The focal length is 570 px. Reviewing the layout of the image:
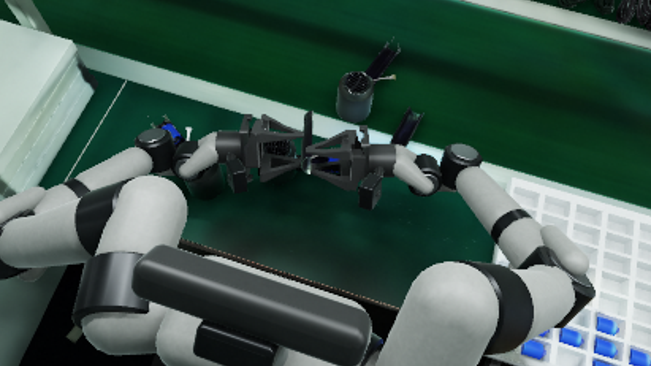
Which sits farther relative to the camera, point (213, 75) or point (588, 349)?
point (213, 75)

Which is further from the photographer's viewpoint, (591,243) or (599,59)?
(599,59)

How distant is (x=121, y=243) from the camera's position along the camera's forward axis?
592mm

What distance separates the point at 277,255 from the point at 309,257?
6.1 centimetres

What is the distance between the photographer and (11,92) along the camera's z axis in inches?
41.81

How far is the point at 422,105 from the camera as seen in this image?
4.101 feet

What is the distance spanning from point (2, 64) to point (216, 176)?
1.536 ft

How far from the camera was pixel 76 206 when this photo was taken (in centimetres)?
64.7

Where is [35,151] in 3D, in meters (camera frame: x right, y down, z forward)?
(-0.568, -0.062, 1.110)

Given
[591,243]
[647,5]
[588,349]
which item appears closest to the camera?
[588,349]

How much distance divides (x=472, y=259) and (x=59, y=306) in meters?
1.041

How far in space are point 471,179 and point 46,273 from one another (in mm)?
1453

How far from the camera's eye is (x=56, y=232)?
2.159ft

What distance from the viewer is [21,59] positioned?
1.093 m

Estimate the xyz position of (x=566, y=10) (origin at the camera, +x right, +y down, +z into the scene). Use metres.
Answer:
(0.578, -0.415, 1.366)

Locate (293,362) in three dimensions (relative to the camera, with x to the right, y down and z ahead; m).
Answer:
(-0.029, 0.164, 0.524)

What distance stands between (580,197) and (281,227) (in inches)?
23.31

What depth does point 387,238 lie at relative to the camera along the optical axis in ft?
3.667

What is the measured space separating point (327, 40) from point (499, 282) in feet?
2.999

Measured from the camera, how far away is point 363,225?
1.127 metres

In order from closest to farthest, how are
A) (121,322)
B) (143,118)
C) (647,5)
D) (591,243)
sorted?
(121,322), (591,243), (143,118), (647,5)

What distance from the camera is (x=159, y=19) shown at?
4.347ft

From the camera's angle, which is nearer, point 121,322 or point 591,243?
point 121,322
